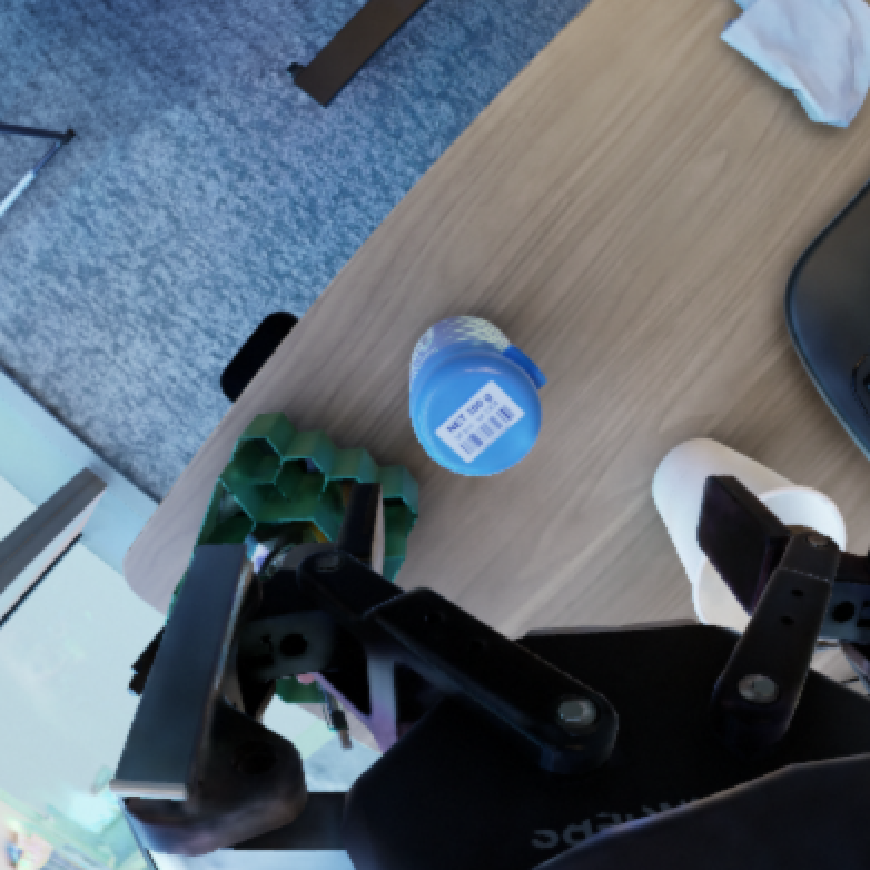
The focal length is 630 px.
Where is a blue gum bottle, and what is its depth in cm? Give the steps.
Pixel: (497, 397)
Endpoints: (409, 390), (540, 402)
Apparent size = √((540 − 409)² + (402 − 390)²) = 132 px
True size ≈ 5.5 cm
Distance = focal length × true size ÷ apparent size = 630 × 5.5 ÷ 132 = 26.2 cm
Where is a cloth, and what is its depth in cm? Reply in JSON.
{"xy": [842, 56], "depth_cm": 26.9}
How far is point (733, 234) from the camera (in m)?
0.32
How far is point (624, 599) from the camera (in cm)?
39.8
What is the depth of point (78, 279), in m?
1.04
